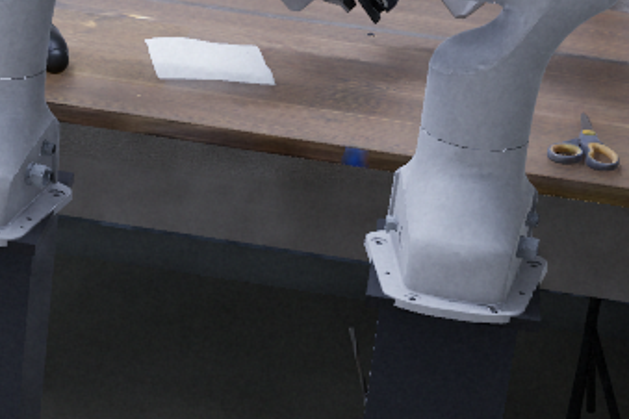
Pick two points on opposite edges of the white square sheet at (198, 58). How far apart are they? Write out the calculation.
Real size: about 14.7 cm
Edges: (150, 56), (264, 63)
Size in the image = sqrt((264 - 150)^2 + (63 - 56)^2) = 114 px
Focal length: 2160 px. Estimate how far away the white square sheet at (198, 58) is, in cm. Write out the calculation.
Distance = focal length * real size / size in the image = 2160 * 14.7 / 114 = 278.5 cm
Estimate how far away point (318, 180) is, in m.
3.337
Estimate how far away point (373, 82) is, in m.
2.752
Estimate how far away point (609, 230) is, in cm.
329.3
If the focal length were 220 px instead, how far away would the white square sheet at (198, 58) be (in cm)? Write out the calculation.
Distance = focal length * real size / size in the image = 220 * 14.7 / 114 = 28.4 cm
